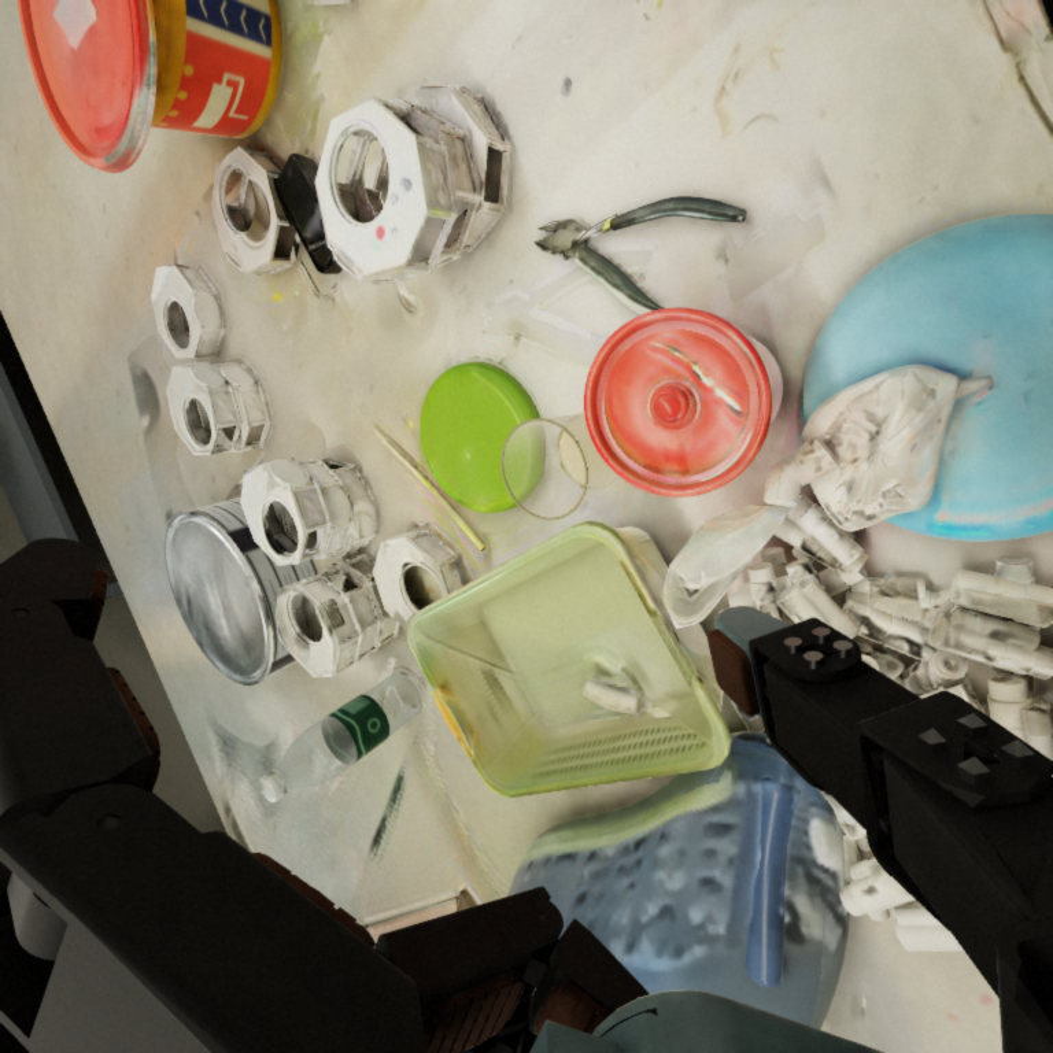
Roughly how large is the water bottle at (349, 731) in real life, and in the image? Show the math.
True span ≈ 18.6 cm
Edge pixels: (285, 779), (415, 684)
Span in the image = √((415 - 285)² + (779 - 684)²) = 161 px
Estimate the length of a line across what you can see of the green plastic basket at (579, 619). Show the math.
True span ≈ 20.8 cm
Edge pixels: (510, 559), (632, 779)
Span in the image = √((632 - 510)² + (779 - 559)²) = 252 px
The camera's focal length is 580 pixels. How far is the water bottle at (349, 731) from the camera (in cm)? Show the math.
Distance = focal length × true span / span in the image = 580 × 18.6 / 161 = 67.0 cm
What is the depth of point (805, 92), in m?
0.36
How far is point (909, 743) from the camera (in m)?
0.10
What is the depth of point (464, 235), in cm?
48.3
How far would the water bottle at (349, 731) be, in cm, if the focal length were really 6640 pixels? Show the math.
Distance = focal length × true span / span in the image = 6640 × 18.6 / 161 = 767.1 cm
